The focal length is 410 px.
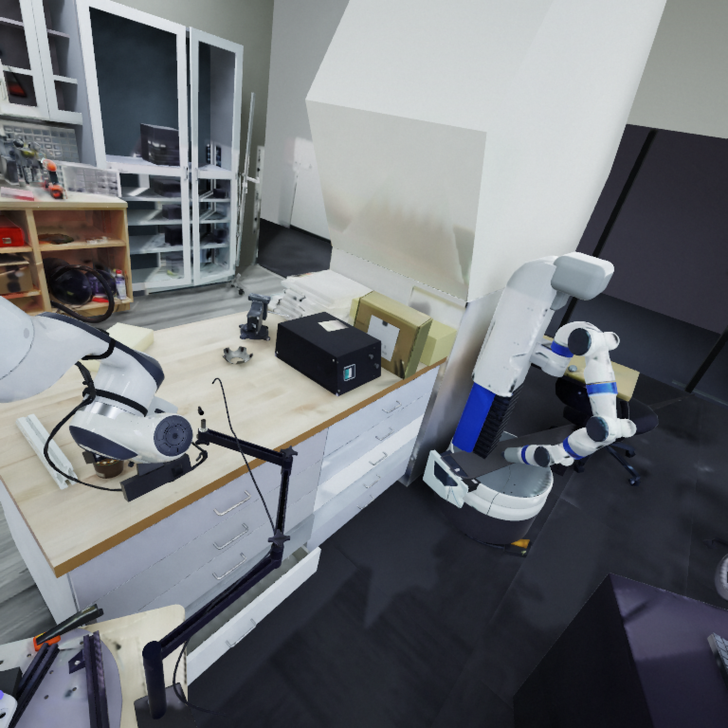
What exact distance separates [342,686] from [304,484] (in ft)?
2.428

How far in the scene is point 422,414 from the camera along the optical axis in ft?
6.826

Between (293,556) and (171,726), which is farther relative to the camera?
(293,556)

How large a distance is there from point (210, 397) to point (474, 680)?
1450 mm

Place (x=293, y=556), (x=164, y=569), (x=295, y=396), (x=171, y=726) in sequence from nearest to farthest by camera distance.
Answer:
(x=171, y=726) → (x=164, y=569) → (x=295, y=396) → (x=293, y=556)

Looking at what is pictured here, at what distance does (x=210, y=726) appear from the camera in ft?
4.316

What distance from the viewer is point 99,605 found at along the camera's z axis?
950 mm

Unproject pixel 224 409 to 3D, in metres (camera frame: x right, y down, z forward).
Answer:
(-0.442, 0.145, 1.307)

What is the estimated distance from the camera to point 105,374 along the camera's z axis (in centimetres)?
68.4

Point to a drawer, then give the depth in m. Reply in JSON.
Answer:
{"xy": [178, 531], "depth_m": 1.048}

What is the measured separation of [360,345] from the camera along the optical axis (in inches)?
60.80

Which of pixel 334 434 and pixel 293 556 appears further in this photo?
pixel 293 556

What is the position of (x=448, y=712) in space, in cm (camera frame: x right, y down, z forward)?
(30.2, 124.0, 147.1)

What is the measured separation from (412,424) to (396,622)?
0.845 meters

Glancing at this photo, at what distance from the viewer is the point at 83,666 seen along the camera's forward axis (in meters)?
0.753

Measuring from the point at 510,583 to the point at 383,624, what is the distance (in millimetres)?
677

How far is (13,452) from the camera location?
39.99 inches

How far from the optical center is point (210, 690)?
1395 millimetres

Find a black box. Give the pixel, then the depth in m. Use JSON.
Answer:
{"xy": [338, 360], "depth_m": 1.441}
